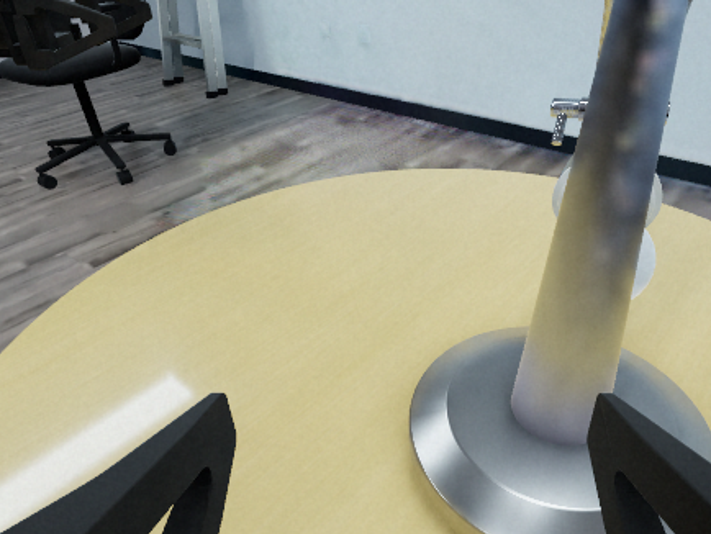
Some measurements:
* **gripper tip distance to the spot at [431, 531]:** 16.8 centimetres
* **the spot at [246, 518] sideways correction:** left 7.6 centimetres
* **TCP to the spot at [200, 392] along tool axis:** 16.1 centimetres
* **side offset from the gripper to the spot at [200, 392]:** left 12.6 centimetres
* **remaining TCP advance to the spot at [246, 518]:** 7.7 centimetres
